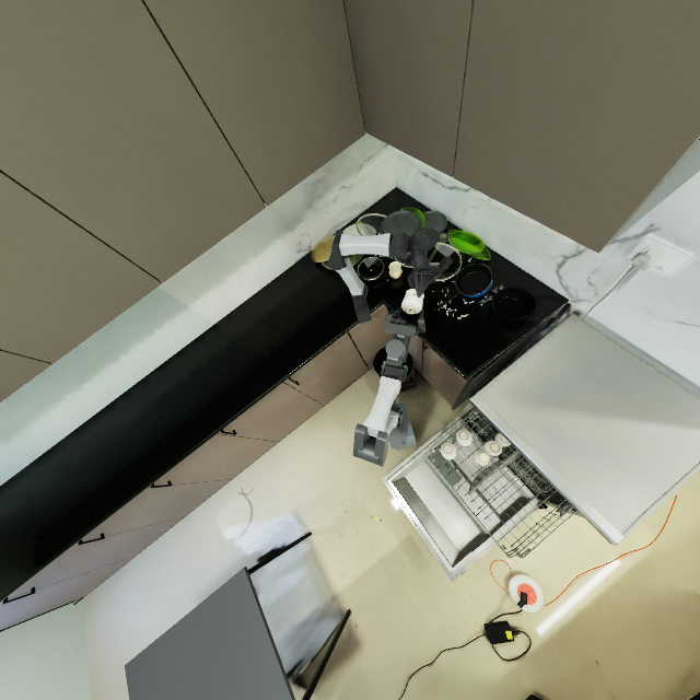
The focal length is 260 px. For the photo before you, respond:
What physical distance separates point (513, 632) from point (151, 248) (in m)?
2.384

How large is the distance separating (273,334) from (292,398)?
0.447m

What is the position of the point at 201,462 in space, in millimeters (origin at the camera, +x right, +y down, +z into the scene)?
(-871, 659, 1523)

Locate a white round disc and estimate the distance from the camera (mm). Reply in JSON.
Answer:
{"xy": [528, 595], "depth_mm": 1366}

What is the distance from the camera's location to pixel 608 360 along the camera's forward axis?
1002 mm

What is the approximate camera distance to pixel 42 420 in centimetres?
136.5

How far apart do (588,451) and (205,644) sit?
165.1cm

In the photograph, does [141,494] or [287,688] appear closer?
[287,688]

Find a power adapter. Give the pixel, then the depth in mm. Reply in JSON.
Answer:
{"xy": [496, 637], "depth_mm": 1350}

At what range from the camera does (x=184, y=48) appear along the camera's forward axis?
1.893 feet

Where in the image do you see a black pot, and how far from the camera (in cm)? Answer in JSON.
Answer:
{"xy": [505, 311], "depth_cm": 116.2}

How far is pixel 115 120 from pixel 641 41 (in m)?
0.966

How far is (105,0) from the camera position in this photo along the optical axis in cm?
48.6

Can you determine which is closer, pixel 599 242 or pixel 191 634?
pixel 599 242

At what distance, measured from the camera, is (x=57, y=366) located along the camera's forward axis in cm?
122.4

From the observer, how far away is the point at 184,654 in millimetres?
1045

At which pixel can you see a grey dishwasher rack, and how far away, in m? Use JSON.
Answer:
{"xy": [489, 473], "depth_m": 1.249}

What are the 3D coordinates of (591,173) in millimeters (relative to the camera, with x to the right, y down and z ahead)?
(453, -331, 486)

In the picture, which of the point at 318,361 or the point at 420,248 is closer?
the point at 420,248

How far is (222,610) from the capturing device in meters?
1.071

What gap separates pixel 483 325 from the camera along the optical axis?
3.818 feet
